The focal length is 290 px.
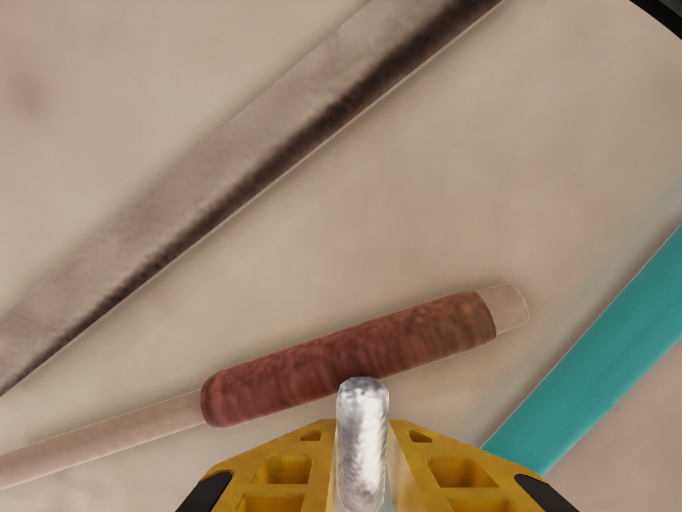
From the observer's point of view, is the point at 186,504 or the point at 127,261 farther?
the point at 127,261

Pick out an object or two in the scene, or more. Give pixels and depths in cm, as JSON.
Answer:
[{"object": "long metal bar", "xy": [235, 151], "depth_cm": 7.1}]

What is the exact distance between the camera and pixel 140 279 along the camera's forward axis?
0.079m

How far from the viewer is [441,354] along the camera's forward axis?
7.7 centimetres

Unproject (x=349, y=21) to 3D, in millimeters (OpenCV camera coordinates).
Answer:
(2, -52, 64)

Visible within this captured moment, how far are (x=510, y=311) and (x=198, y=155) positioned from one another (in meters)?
0.090

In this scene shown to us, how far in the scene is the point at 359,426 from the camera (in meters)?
0.069

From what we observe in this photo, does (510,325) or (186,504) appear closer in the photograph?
(186,504)

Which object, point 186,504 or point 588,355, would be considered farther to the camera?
point 588,355

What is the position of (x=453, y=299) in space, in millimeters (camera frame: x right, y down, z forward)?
(31, 12, 80)

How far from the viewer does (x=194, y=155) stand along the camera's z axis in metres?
0.071

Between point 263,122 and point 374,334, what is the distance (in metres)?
0.062

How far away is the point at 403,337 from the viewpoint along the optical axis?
0.077 metres

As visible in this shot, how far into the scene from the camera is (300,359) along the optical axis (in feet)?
0.267

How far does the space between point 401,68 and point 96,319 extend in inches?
4.16

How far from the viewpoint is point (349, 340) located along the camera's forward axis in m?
0.081

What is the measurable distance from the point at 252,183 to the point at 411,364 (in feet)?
0.209

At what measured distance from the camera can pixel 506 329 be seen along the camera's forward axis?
7.8cm
